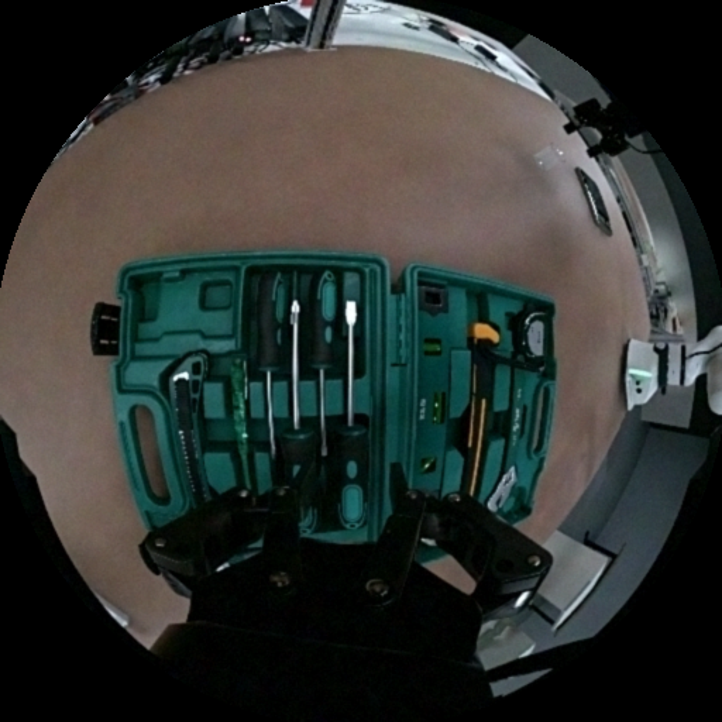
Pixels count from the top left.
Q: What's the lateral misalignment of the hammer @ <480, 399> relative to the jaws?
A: Right: 5.0 in
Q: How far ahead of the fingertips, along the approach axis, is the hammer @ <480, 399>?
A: 4.1 in
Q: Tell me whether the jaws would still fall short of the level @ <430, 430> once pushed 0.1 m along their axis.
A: No
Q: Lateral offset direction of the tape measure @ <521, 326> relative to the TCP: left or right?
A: Right
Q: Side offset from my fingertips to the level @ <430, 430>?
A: Right: 2.7 in
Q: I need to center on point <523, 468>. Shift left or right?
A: Right
